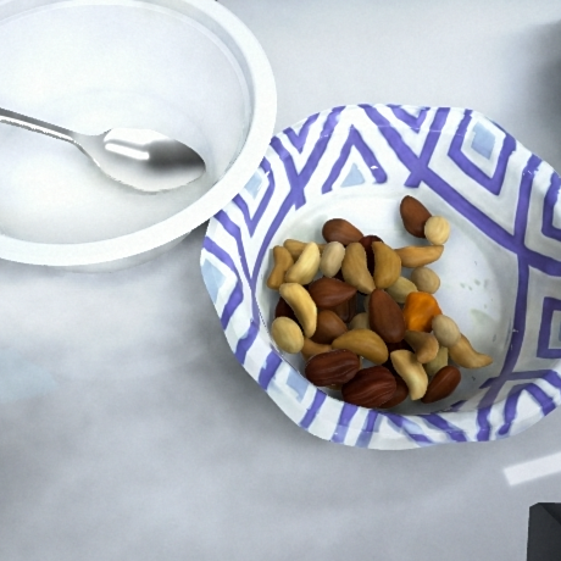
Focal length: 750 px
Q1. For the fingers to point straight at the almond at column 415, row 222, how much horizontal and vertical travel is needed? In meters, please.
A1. right 0.082 and up 0.043

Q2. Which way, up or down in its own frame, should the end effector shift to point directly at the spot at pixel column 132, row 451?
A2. down

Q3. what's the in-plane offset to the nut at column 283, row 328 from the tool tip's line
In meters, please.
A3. right 0.022 and up 0.003

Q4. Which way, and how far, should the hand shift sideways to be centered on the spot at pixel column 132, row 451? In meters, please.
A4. left 0.036

